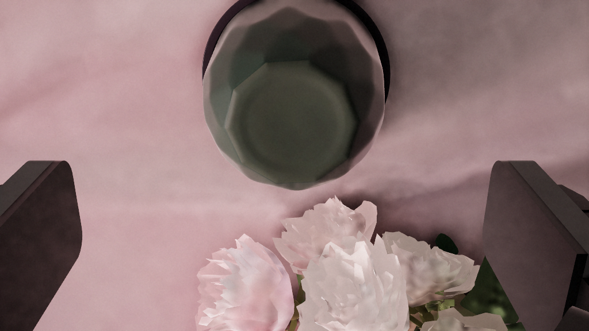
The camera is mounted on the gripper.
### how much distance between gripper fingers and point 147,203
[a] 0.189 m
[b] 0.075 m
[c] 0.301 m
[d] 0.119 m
a

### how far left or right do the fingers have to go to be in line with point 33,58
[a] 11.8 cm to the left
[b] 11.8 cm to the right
a

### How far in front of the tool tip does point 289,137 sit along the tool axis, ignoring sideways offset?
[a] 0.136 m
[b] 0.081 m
b

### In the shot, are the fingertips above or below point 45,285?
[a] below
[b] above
b

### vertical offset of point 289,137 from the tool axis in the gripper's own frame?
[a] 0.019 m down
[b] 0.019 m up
a

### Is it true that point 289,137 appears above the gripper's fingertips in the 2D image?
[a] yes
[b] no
a

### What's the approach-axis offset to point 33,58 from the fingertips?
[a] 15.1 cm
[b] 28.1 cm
a

